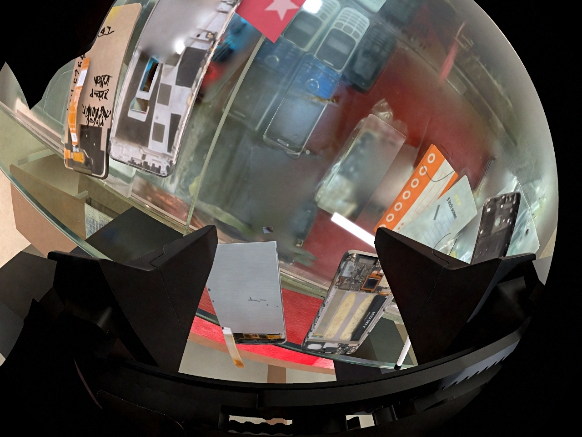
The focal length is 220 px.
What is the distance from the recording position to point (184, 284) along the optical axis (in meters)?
0.076

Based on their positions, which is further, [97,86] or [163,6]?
[97,86]

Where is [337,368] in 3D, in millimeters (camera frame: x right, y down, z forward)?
(119, 384, 481)

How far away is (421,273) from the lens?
0.075m

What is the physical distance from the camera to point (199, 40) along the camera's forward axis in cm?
10.8

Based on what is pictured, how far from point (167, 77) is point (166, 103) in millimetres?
19

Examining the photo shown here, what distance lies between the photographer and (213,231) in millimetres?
104

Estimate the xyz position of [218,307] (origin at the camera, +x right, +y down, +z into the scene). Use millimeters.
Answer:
(-70, 86, 198)

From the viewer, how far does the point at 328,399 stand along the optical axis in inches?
1.08

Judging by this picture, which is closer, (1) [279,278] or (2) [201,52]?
(2) [201,52]

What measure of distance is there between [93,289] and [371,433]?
0.213ft

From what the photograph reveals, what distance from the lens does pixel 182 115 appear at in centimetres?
12.8

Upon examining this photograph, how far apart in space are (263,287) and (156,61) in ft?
0.651

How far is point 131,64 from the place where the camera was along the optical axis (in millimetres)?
108

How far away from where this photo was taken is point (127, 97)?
119 millimetres

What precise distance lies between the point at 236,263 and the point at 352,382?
0.488 feet

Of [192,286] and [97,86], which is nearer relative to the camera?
[192,286]
